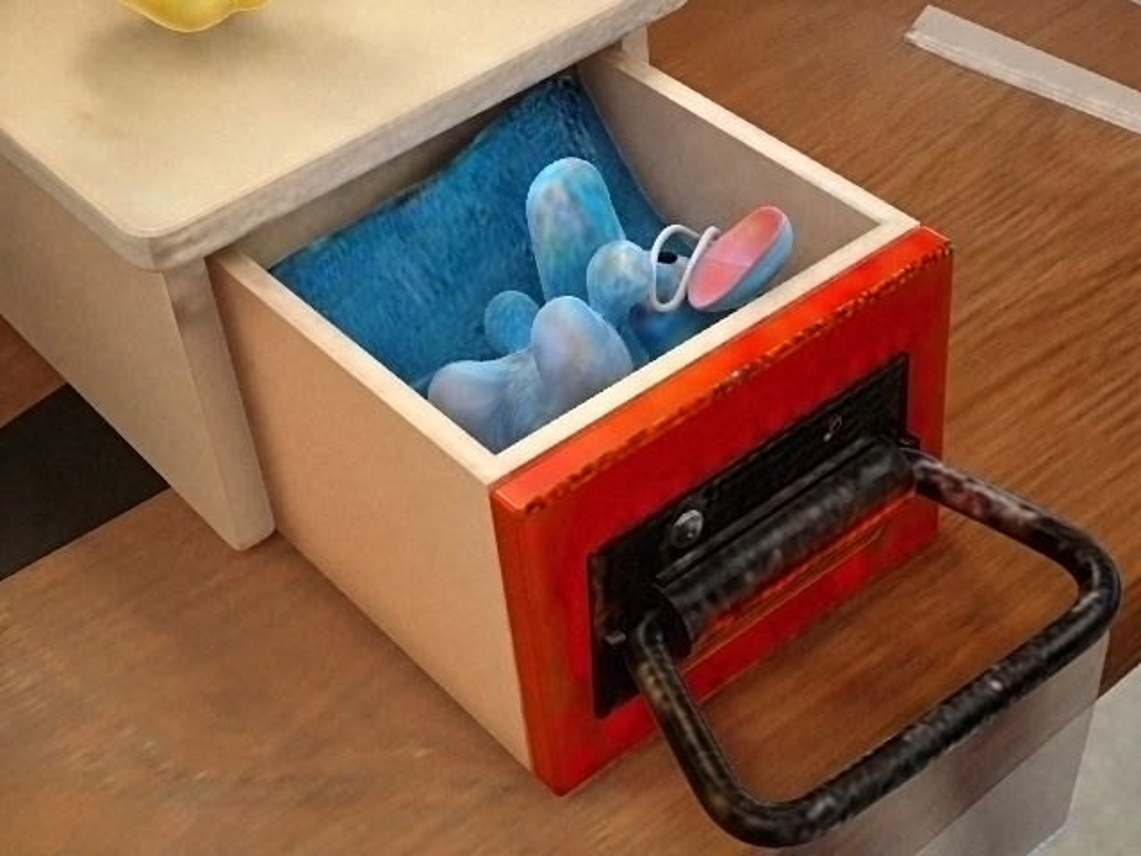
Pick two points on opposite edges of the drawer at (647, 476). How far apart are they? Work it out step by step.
True span: about 14.0 cm
Edge pixels: (372, 620), (950, 318)
Span in pixels = sqrt((950 - 372)^2 + (620 - 318)^2) = 652 px
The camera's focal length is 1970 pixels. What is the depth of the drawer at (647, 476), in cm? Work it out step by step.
Distance = focal length * true span / span in pixels = 1970 * 14.0 / 652 = 42.3 cm
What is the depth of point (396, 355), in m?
0.449
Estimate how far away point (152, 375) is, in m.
0.446
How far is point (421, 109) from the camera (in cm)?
41.7
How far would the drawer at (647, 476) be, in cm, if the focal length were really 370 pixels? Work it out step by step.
Distance = focal length * true span / span in pixels = 370 * 14.0 / 652 = 7.9 cm
